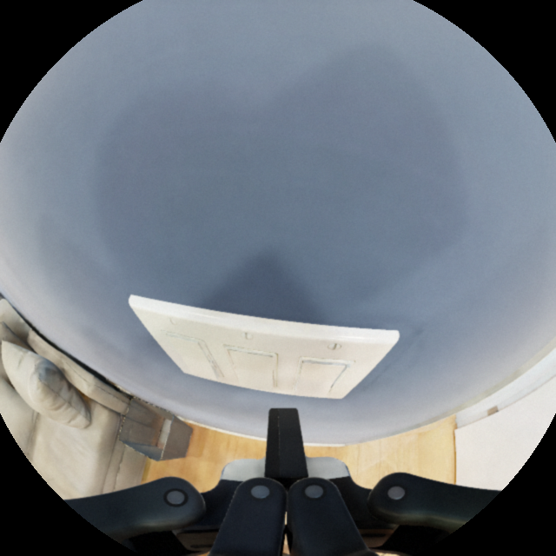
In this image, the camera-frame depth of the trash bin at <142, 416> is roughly 80.2 centimeters.
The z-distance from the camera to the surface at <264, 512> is 2.4 centimeters.
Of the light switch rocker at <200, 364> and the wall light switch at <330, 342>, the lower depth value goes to the wall light switch.
